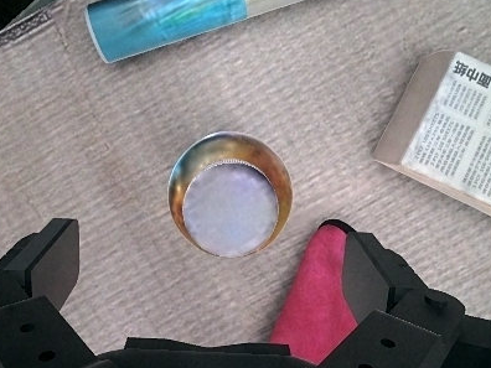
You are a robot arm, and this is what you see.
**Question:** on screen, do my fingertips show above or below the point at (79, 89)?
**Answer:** Below

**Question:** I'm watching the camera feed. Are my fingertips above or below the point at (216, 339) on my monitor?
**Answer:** Above

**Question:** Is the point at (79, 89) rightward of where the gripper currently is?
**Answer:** No

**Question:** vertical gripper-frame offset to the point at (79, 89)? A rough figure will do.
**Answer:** 3 cm up

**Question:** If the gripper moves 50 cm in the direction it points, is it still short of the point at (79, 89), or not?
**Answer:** No

